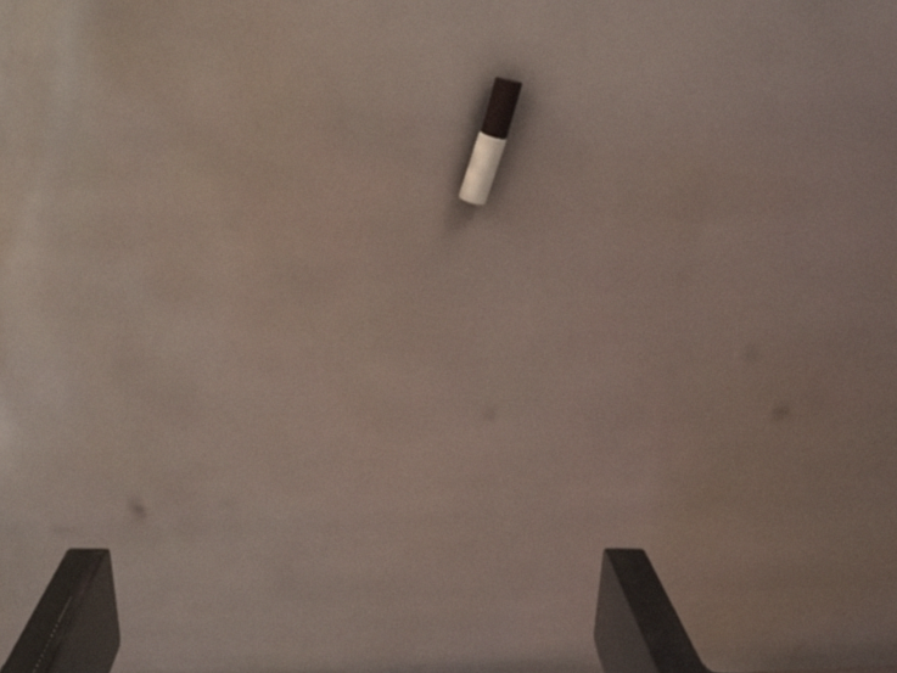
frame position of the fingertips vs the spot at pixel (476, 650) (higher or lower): higher
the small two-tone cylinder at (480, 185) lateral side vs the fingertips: right
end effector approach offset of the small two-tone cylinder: 0.158m
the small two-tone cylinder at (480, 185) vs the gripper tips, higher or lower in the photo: higher
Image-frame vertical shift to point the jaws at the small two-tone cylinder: up
